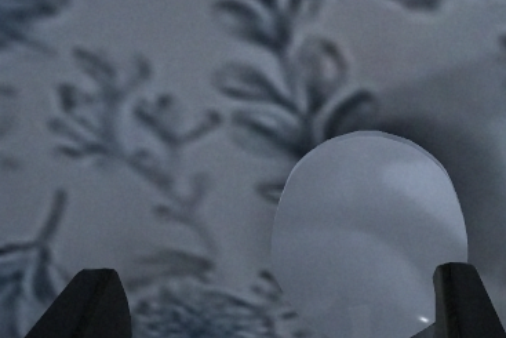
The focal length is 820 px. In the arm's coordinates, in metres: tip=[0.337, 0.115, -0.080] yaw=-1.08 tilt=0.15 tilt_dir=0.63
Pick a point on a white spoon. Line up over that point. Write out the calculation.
White spoon: pixel (352, 186)
Spot straight below the gripper: (290, 196)
Gap right in the picture ≈ 0.009 m
Gap up in the picture ≈ -0.002 m
Picture right, in the arm's axes = (cos(yaw), sin(yaw)) = (cos(-1.08), sin(-1.08)) = (0.471, -0.882)
Picture up, in the arm's axes = (-sin(yaw), cos(yaw)) = (0.882, 0.471)
Move = gap right * picture right + gap up * picture up = 0.009 * (0.471, -0.882) + (-0.002) * (0.882, 0.471) = (0.002, -0.009) m
Goal = tip + move = (0.337, 0.115) + (0.002, -0.009) = (0.339, 0.106) m
Length of the move = sqrt(0.002^2 + (-0.009)^2) = 0.009 m
Lined up to begin with (within 0.02 m)? 0.009 < 0.02, so yes
